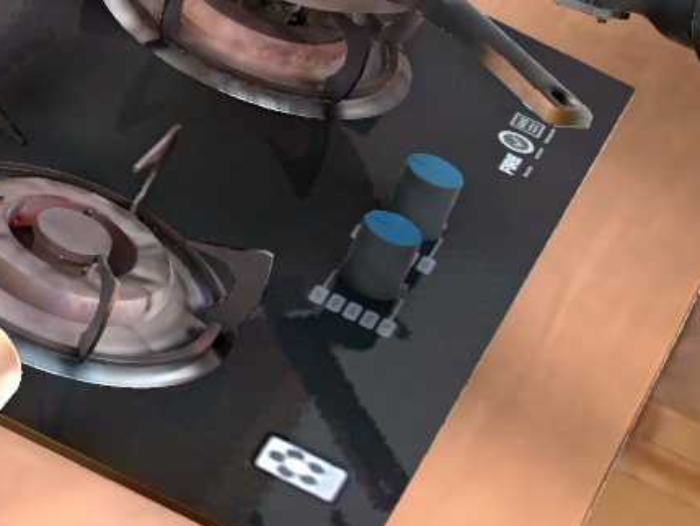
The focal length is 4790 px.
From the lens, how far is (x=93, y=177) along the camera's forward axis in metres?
2.820

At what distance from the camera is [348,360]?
9.031 ft

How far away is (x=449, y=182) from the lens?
289.6 centimetres

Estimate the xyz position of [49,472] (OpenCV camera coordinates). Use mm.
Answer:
(-159, 111, 2552)

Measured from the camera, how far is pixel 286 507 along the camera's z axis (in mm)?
2596

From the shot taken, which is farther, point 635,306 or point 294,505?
point 635,306

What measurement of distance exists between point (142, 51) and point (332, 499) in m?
0.455

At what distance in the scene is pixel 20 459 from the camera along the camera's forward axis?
2552mm

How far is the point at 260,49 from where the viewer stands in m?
3.005

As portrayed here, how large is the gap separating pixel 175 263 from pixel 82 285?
114 millimetres

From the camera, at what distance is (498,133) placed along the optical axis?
3064mm

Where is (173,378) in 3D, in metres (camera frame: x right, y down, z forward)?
(-0.098, 0.064, 2.661)

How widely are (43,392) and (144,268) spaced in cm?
13.2

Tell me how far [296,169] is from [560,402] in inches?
9.19

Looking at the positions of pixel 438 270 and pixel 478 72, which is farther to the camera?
pixel 478 72

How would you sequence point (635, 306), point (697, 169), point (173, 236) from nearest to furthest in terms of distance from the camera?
point (173, 236), point (635, 306), point (697, 169)

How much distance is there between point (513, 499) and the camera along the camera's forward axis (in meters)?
2.707
